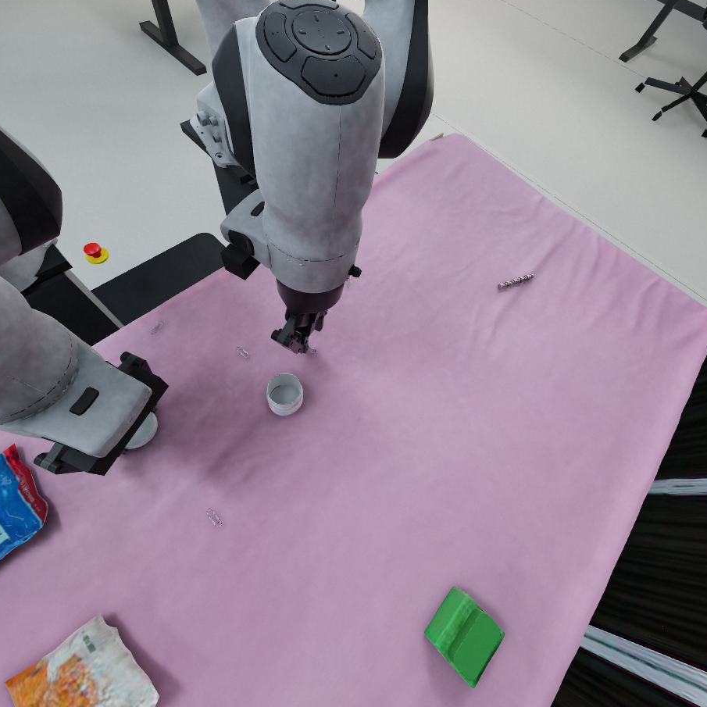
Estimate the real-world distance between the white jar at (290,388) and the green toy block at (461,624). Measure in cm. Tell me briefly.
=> ~34.6 centimetres
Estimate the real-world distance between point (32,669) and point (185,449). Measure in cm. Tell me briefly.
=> ~23.7 centimetres
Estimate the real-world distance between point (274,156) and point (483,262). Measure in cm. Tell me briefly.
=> ~54.4 centimetres
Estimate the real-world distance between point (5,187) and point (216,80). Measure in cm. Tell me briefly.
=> ~16.2 centimetres
